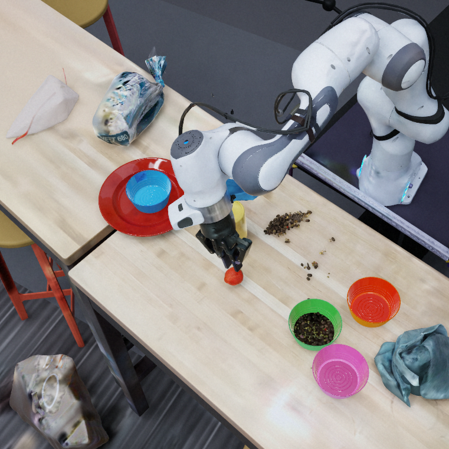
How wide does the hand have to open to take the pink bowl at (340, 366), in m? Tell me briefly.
To grasp the pink bowl at (340, 366), the gripper must open about 0.12 metres.
